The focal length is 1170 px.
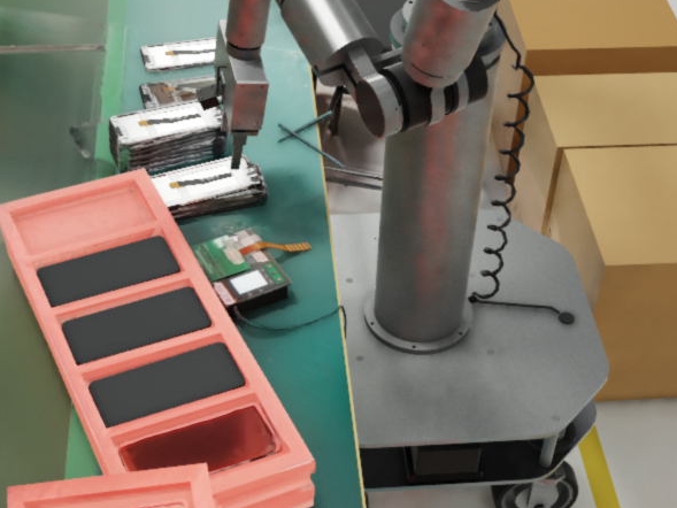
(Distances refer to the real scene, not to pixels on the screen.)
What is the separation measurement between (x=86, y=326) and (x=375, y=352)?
72.7 centimetres

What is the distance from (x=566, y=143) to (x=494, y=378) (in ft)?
2.201

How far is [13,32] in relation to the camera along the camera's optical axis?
2.038 metres

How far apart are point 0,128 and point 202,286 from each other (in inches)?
22.95

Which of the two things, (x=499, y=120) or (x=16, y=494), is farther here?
(x=499, y=120)

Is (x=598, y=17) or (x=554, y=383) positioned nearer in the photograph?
(x=554, y=383)

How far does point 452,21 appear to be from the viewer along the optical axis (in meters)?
1.220

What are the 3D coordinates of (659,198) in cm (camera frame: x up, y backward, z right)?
(10.9, -231.5, 63.3)

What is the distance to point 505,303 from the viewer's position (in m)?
2.103

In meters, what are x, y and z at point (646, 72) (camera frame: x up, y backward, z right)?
(0.423, -2.772, 0.723)

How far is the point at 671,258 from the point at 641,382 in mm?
335

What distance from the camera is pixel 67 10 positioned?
2095mm

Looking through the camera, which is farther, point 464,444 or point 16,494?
point 464,444

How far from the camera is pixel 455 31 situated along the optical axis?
1234 mm

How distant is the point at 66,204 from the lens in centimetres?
156.3

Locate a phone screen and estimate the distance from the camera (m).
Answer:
(55,282), 1.447 m

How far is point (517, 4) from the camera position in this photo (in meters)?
2.849

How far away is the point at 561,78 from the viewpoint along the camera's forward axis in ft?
8.583
